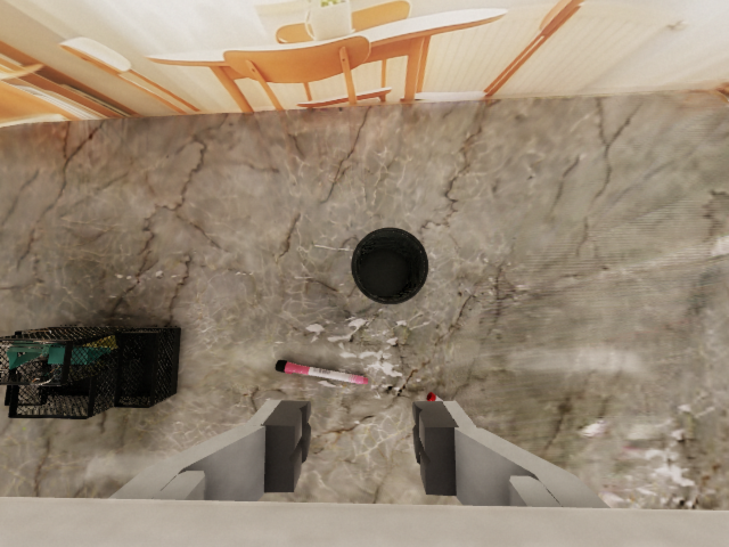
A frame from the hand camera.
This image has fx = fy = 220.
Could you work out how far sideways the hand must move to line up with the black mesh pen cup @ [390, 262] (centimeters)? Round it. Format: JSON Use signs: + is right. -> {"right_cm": 4}
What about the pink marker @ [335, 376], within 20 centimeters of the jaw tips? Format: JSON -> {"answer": false}
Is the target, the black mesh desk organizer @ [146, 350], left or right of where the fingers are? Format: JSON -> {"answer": "left"}
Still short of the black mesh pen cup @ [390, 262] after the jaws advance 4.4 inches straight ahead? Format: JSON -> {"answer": true}
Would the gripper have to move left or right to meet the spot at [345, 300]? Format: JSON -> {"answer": "left"}
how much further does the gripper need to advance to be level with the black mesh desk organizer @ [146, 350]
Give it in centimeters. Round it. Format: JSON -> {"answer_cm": 26}
